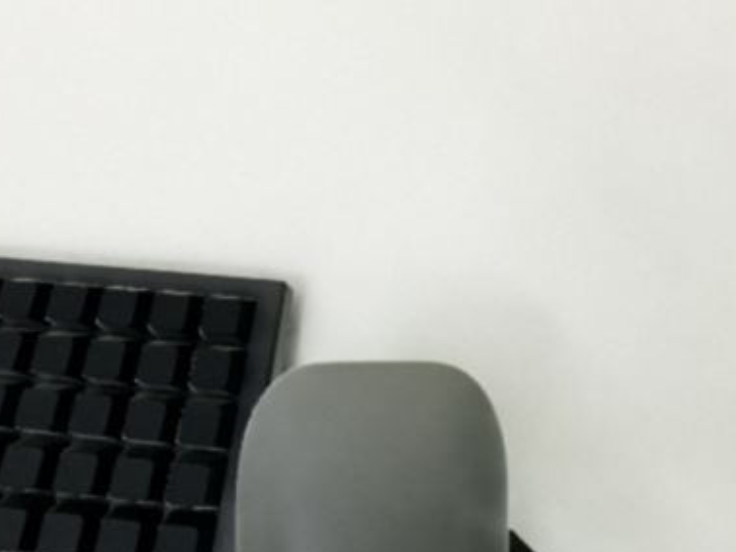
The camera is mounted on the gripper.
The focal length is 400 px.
### Which one is closer to the lens, pixel column 321, row 492 or pixel column 182, row 414, in this image? Answer in a sentence.
Weighing pixel column 321, row 492 against pixel column 182, row 414 for camera distance, the nearer is pixel column 321, row 492.

### Which sits closer to the camera, pixel column 449, row 137 or pixel column 414, row 373, in this frame? Answer in a sentence.
Between pixel column 449, row 137 and pixel column 414, row 373, the one closer to the camera is pixel column 414, row 373.

### distance camera pixel column 643, row 340
Answer in a sentence.
The camera sees pixel column 643, row 340 at a depth of 147 millimeters.

